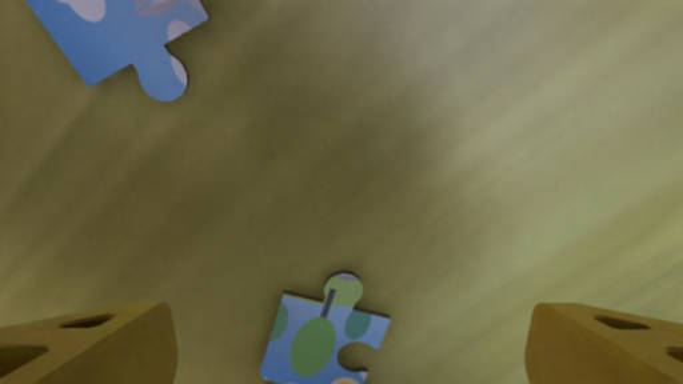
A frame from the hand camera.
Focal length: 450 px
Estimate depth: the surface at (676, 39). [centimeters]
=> 13.1
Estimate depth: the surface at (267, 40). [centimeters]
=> 13.0
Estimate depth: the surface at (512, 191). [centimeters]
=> 15.0
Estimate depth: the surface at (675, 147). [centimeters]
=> 14.5
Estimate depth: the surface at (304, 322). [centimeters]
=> 16.6
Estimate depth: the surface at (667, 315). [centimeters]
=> 17.1
